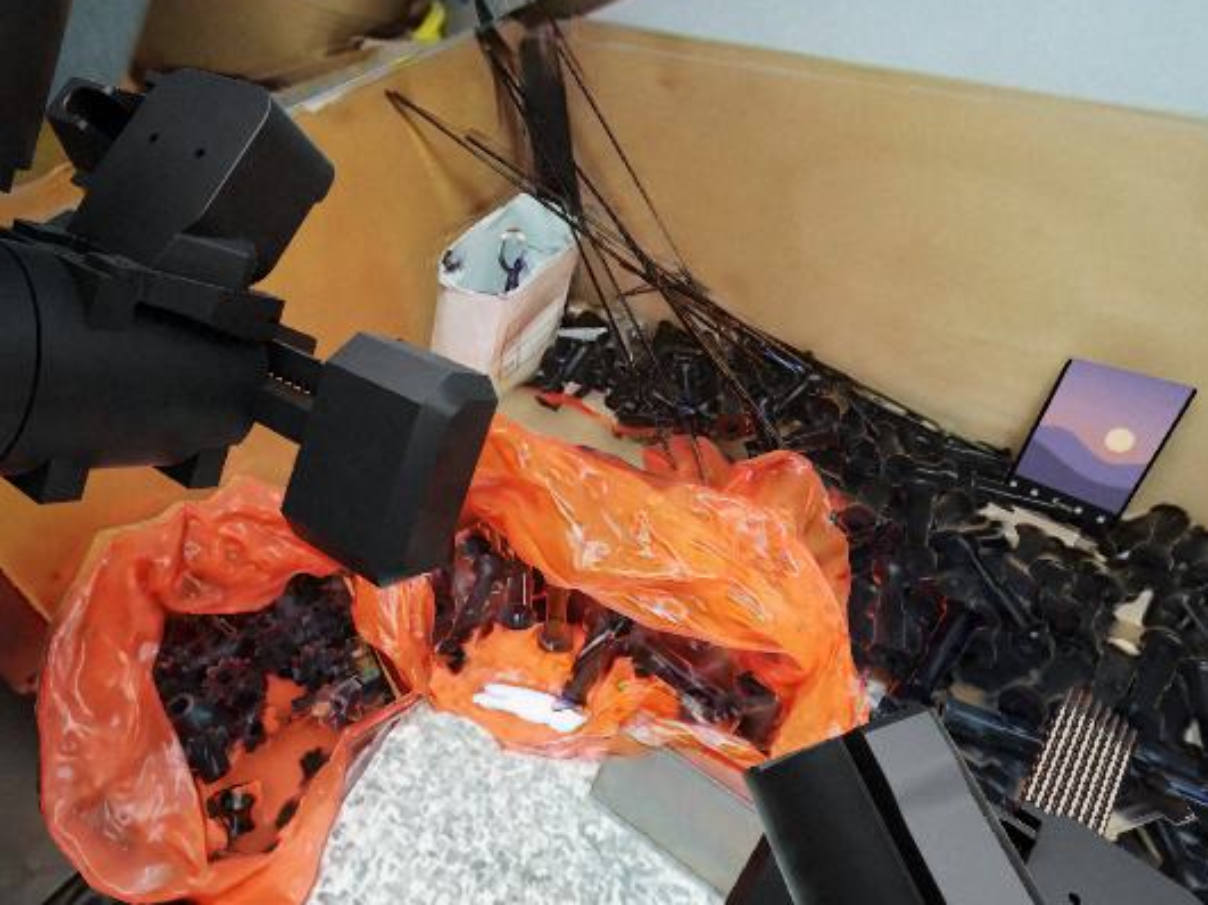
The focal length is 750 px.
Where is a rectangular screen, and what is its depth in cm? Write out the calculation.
Pixel: (1063, 451)
Edges: (1057, 500), (1134, 373)
Size in pixels = √((1134 - 1057)² + (500 - 373)²) = 149 px
Physical size ≈ 11.2 cm
Depth = focal length · physical size / size in pixels = 750 · 11.2 / 149 = 56.4 cm
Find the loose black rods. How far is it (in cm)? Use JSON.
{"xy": [656, 280], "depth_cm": 59.3}
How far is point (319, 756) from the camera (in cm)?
47.7
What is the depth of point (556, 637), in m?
0.488
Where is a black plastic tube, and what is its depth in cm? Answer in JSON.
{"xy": [1072, 612], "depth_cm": 48.1}
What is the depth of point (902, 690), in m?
0.443
